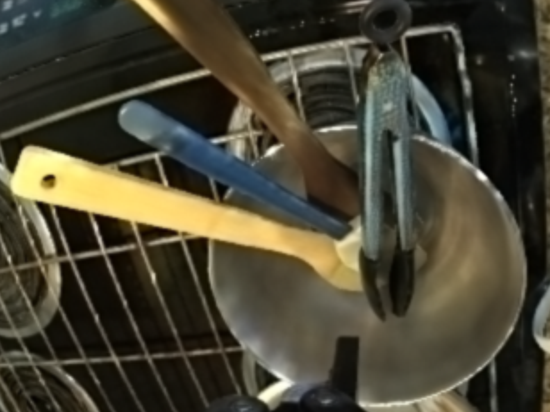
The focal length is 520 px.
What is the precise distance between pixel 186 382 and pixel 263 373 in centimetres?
10.0

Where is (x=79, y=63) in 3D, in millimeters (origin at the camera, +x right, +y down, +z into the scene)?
(-180, -129, 439)

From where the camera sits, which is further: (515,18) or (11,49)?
(11,49)

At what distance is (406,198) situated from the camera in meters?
0.284

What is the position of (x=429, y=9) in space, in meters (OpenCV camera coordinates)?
(0.113, -0.154, 0.367)

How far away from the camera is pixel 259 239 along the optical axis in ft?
1.072

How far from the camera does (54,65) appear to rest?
44.5cm

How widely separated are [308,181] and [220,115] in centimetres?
15.8

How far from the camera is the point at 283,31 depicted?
15.63 inches

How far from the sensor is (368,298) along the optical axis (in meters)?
0.353

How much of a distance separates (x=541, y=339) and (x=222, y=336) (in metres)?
0.308

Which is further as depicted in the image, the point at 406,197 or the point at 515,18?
the point at 515,18

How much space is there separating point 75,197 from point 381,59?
16.3 cm

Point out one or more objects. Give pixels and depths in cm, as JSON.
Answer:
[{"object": "silicone scraper", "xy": [145, 129], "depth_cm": 23.9}, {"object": "light wooden spatula", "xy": [70, 181], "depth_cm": 24.7}]

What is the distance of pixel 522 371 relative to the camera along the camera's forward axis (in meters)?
0.464

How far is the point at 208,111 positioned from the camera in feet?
1.422

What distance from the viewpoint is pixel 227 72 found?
214 mm
